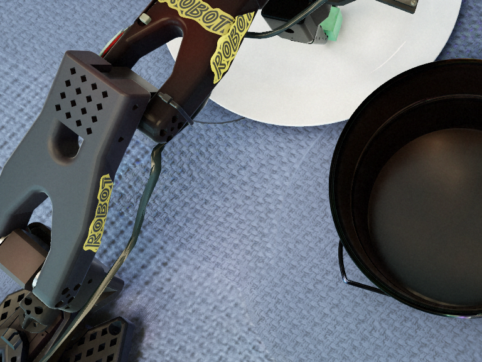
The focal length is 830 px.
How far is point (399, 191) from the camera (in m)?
0.616
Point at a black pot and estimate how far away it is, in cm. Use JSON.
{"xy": [462, 173], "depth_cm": 61.3}
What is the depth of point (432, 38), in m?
0.636
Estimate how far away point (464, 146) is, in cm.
61.9
